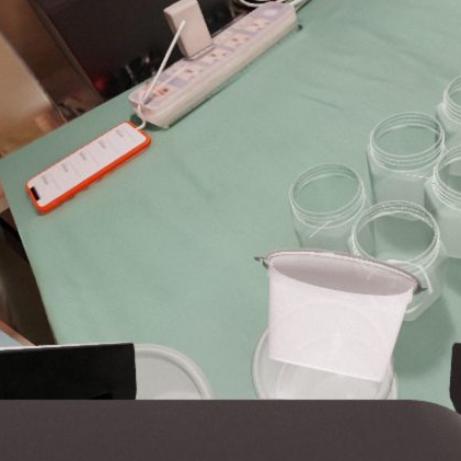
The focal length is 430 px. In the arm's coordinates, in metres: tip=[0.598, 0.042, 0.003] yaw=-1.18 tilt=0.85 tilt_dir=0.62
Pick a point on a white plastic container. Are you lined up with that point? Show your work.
White plastic container: pixel (345, 315)
Going straight down, the gripper lands at: (335, 440)
Offset right in the image ≈ 0.012 m
Offset up in the image ≈ 0.039 m
Image right, in the arm's axes = (cos(yaw), sin(yaw)) = (cos(-1.18), sin(-1.18)) = (0.381, -0.925)
Image up, in the arm's axes = (-sin(yaw), cos(yaw)) = (0.925, 0.381)
Move = offset right × image right + offset up × image up = 0.012 × (0.381, -0.925) + 0.039 × (0.925, 0.381) = (0.041, 0.004) m
New position = tip + move = (0.598, 0.042) + (0.041, 0.004) = (0.639, 0.046) m
Distance to move = √(0.041² + 0.004²) = 0.041 m
Lined up (within 0.02 m)? 0.041 ≥ 0.02, so no
